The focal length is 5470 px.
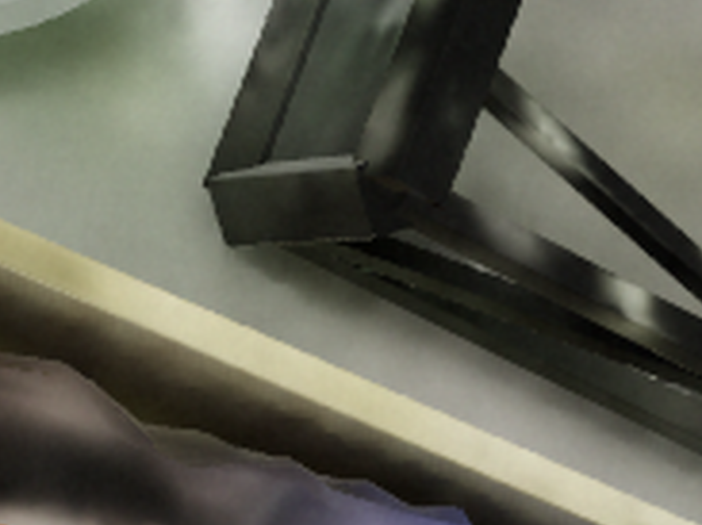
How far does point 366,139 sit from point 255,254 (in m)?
0.050

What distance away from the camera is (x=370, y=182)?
30.64 inches

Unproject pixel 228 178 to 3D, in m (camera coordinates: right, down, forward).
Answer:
(-0.018, -0.013, 0.812)

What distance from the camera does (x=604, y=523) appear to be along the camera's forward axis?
77.4 cm

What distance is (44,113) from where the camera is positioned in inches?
31.82

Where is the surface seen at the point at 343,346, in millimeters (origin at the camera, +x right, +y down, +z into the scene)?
(-1, 13, 832)

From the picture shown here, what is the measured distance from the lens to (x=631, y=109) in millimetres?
859

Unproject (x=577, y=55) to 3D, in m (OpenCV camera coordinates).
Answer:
(0.035, -0.032, 0.855)

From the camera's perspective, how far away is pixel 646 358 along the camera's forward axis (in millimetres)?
818

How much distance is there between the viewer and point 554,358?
2.764 feet

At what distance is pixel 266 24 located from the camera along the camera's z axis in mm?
827

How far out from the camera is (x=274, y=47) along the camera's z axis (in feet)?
2.700

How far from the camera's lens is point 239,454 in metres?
0.765
